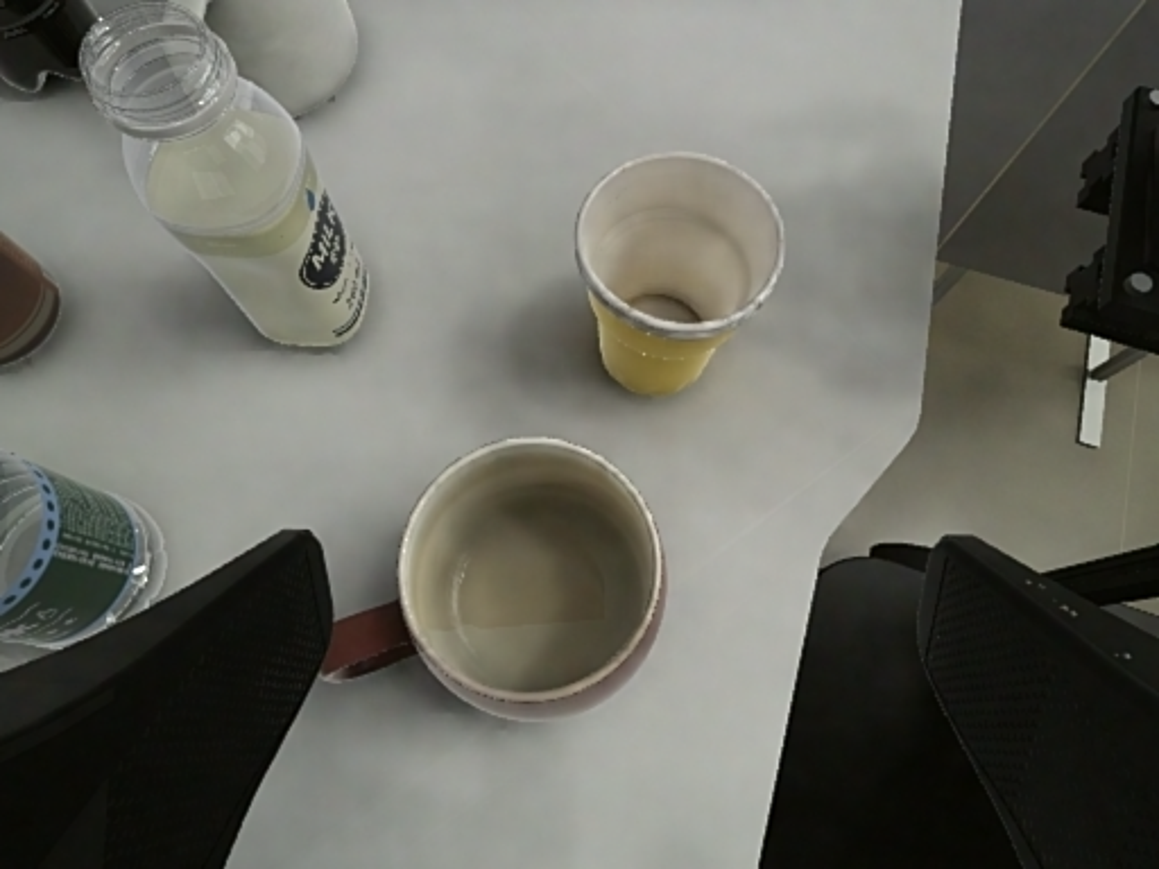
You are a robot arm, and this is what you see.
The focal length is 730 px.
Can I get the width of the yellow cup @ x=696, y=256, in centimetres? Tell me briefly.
The yellow cup @ x=696, y=256 measures 7.2 centimetres across.

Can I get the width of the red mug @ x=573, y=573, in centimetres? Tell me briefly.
The red mug @ x=573, y=573 measures 8.0 centimetres across.

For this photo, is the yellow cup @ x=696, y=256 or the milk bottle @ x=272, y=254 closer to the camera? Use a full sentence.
Of the yellow cup @ x=696, y=256 and the milk bottle @ x=272, y=254, the camera is closer to the milk bottle.

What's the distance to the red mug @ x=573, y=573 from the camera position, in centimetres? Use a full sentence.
In camera coordinates, the red mug @ x=573, y=573 has a depth of 29.5 centimetres.

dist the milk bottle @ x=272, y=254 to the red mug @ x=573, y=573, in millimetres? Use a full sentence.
In the real scene, the milk bottle @ x=272, y=254 and the red mug @ x=573, y=573 are separated by 165 millimetres, point to point.

